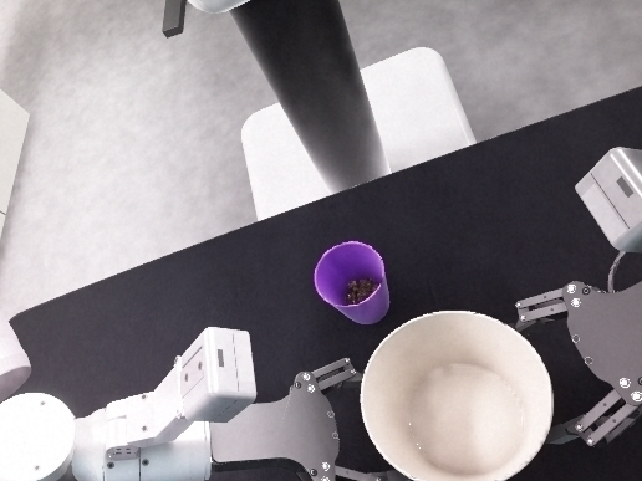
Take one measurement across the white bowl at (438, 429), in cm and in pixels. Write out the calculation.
Real span ~ 13.2 cm
Edge pixels: (360, 400), (553, 400)
Apparent span = 553 - 360 = 193 px
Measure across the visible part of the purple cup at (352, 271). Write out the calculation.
Real span ~ 7.2 cm
Edge pixels: (352, 242), (352, 319)
Apparent span = 319 - 242 = 77 px
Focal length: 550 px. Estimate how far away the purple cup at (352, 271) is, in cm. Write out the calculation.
Depth = focal length * real span / apparent span = 550 * 7.2 / 77 = 51.4 cm
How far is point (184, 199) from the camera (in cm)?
170.6
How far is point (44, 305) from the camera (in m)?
0.749
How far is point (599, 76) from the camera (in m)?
1.331
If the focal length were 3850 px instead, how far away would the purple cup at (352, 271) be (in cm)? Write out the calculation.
Depth = focal length * real span / apparent span = 3850 * 7.2 / 77 = 360.0 cm
